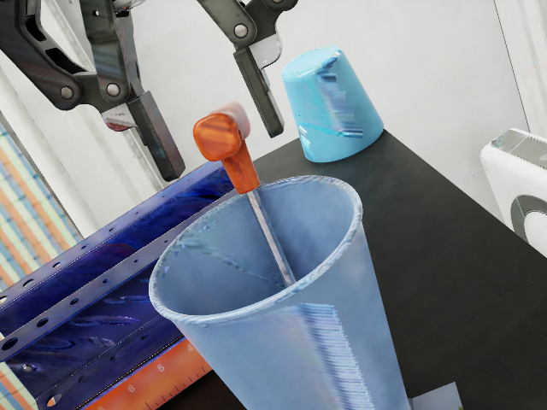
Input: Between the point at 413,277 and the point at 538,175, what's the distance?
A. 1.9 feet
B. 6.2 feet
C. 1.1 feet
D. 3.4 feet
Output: D
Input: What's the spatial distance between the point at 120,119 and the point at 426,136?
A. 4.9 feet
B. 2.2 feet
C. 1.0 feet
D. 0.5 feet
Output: A
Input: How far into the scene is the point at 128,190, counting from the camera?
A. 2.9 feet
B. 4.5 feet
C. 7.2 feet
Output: B
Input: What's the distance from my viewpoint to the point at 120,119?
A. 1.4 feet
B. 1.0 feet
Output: B
